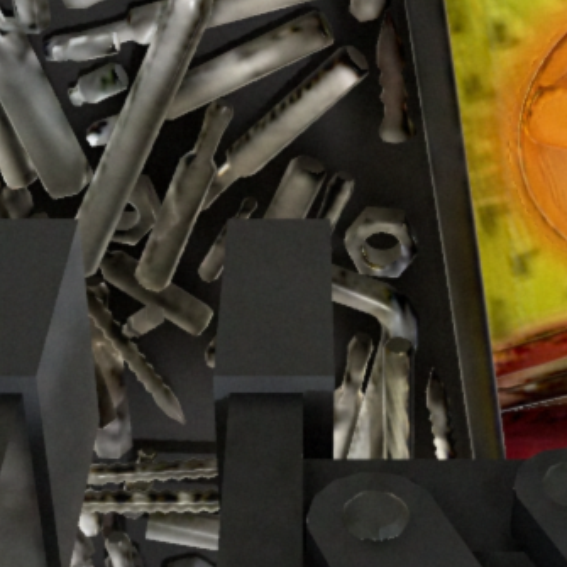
| closer: the point at [432, 14] or the point at [378, 195] | the point at [432, 14] |
| nearest pick (the point at [136, 31], the point at [335, 501]) | the point at [335, 501] |
| camera range to the point at [87, 322] | 95 mm |
| which nearer the point at [146, 420] vs the point at [444, 82] | the point at [444, 82] |
